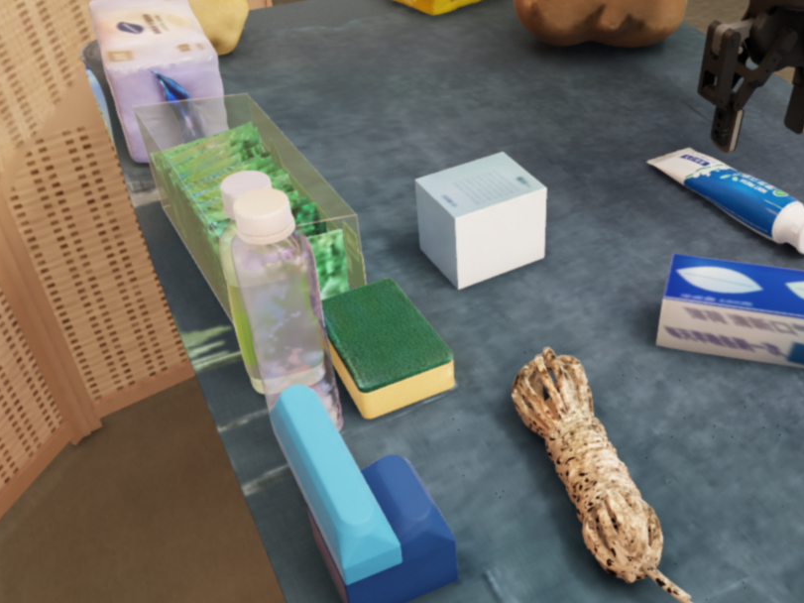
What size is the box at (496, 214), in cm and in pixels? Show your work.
Physical size ≈ 11.4 cm
Endpoints: (419, 239), (546, 199)
Apparent size = √((546 - 419)² + (239 - 199)²) = 133 px
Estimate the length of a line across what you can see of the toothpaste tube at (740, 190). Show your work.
Physical size ≈ 3.8 cm
Endpoints: (727, 213), (750, 175)
Apparent size = √((750 - 727)² + (213 - 175)²) = 44 px
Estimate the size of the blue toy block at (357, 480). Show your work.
Physical size ≈ 13.0 cm
Endpoints: (318, 395), (412, 599)
Apparent size = √((412 - 318)² + (599 - 395)²) = 225 px
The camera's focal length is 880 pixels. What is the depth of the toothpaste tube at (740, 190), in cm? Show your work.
Distance from the camera = focal length × physical size / apparent size = 880 × 3.8 / 44 = 76.0 cm
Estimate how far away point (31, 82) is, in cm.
123.7
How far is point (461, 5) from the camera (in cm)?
117.1
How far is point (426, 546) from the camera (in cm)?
47.8
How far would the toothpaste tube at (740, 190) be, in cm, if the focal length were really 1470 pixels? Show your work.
Distance from the camera = focal length × physical size / apparent size = 1470 × 3.8 / 44 = 127.0 cm
